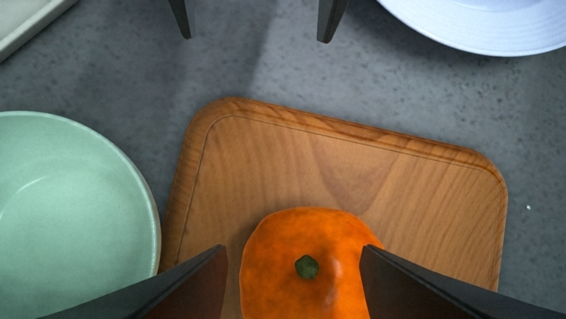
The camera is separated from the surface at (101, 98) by 23.3 cm.
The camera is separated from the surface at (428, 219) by 22.1 cm.
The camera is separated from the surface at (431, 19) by 22.0 cm.
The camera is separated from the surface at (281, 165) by 21.8 cm.
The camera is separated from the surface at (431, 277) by 7.0 cm.
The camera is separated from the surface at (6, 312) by 20.0 cm.
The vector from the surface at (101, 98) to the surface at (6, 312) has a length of 13.9 cm.
